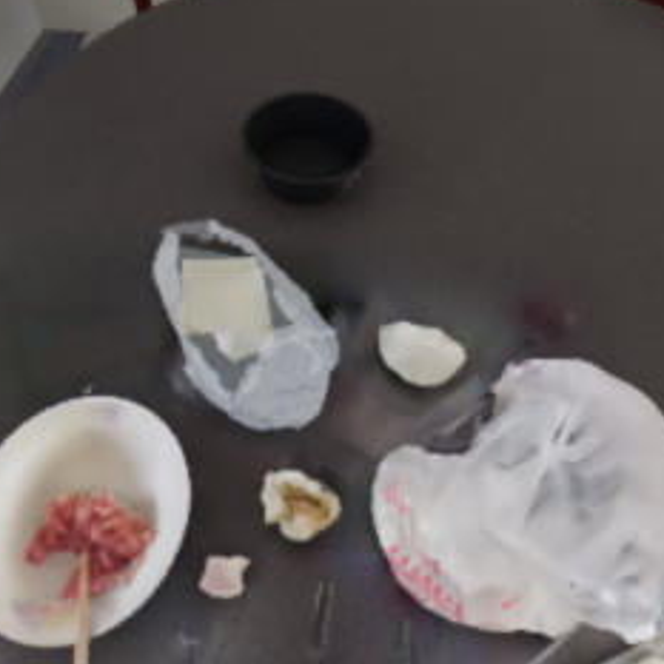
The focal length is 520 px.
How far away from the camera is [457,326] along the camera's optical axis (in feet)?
1.995

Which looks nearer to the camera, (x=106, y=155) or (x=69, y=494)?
(x=69, y=494)

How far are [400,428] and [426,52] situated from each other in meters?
0.640

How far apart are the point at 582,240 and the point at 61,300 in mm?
632

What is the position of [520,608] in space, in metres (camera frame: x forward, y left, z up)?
(0.435, -0.125, -0.183)

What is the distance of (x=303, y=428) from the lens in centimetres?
53.9

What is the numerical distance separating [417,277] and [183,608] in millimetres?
399

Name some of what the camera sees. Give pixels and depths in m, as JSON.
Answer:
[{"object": "white bowl", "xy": [135, 443], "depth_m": 0.482}, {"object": "white plastic bag", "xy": [551, 497], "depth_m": 0.464}]

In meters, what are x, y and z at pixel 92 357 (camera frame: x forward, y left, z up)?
(0.542, 0.259, -0.019)

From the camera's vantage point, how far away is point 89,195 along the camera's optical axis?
63.3 centimetres

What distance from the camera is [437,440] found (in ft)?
1.554

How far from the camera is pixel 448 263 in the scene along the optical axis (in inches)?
25.38

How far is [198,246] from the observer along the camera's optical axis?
0.617m

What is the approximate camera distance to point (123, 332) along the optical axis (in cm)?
55.8

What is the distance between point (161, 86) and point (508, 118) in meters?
0.537

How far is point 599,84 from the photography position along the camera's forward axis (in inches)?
32.77
